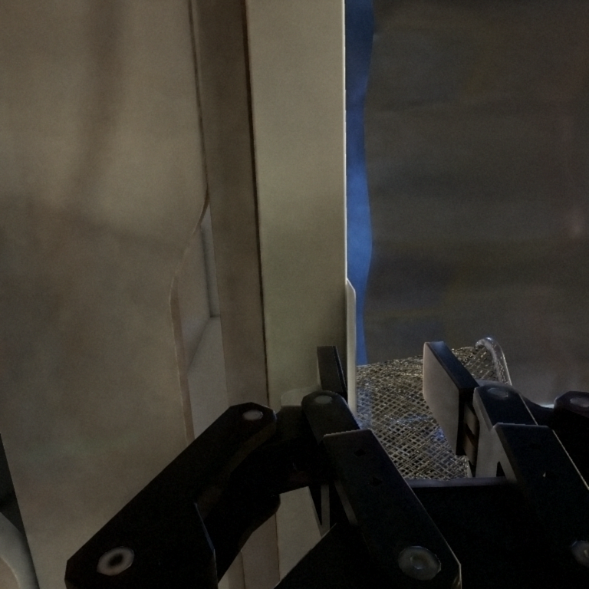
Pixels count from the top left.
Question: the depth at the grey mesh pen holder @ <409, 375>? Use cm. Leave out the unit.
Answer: 35.5

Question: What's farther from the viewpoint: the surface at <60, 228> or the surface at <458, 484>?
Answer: surface at <60, 228>

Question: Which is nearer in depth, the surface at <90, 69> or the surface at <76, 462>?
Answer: surface at <90, 69>

